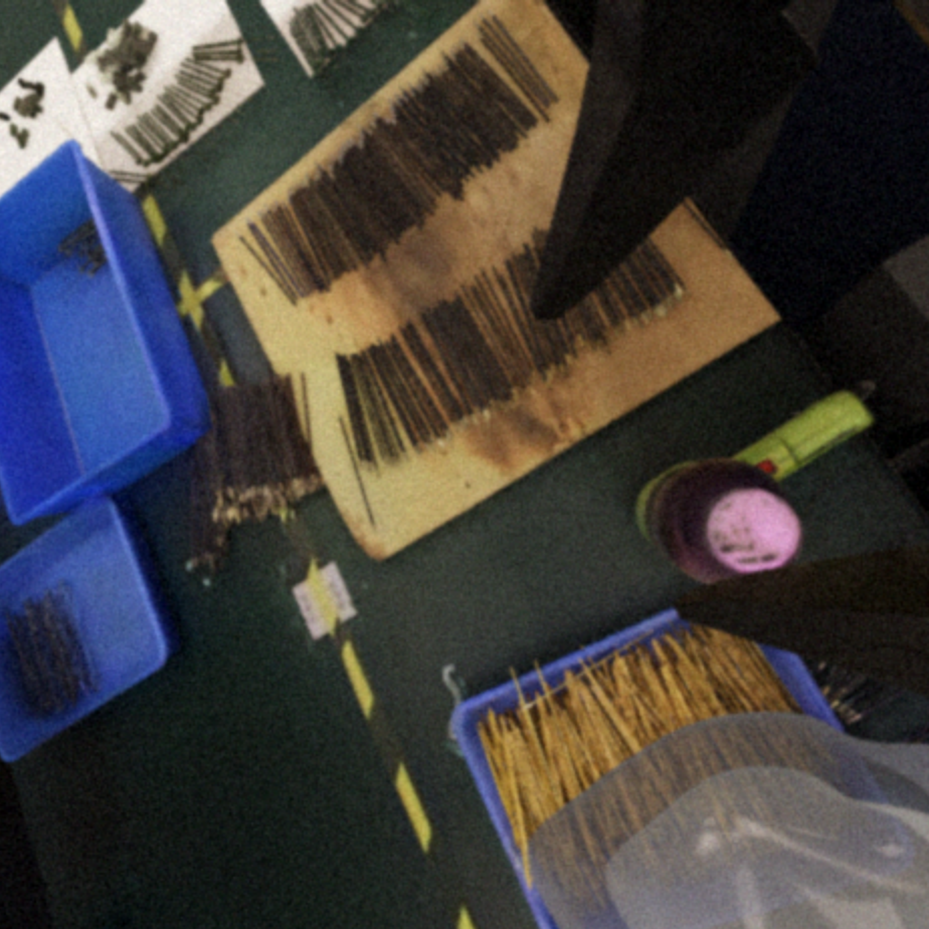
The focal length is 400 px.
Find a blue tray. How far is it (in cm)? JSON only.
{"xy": [125, 596], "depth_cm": 50.3}
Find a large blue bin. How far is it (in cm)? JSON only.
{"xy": [71, 397], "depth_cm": 54.5}
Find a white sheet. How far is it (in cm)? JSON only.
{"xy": [179, 33], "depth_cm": 53.4}
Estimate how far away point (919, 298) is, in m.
0.32
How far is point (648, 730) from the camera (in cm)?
33.3
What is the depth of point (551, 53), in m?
0.40
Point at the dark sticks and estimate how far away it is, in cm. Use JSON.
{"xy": [210, 485], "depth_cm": 46.7}
